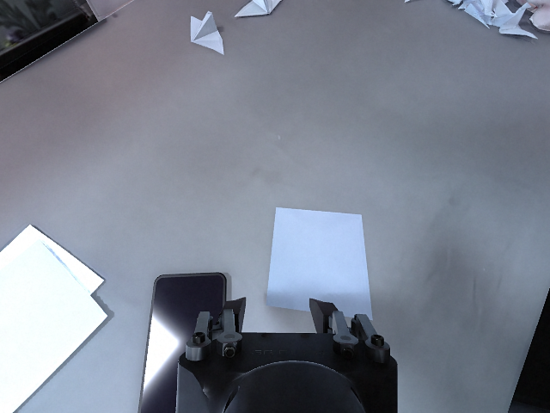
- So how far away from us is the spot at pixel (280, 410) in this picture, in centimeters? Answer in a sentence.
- The spot at pixel (280, 410) is at a depth of 6.3 centimeters.
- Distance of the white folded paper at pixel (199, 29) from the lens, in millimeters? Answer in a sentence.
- From where the picture was taken, the white folded paper at pixel (199, 29) is about 370 millimeters away.
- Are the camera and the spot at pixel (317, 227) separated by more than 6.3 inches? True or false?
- True
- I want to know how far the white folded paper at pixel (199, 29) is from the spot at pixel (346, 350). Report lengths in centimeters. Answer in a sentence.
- The real-world distance between the white folded paper at pixel (199, 29) and the spot at pixel (346, 350) is approximately 43.6 centimeters.
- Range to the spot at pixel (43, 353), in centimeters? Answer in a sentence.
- The camera is separated from the spot at pixel (43, 353) by 22.4 centimeters.
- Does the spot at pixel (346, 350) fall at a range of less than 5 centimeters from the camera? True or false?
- False
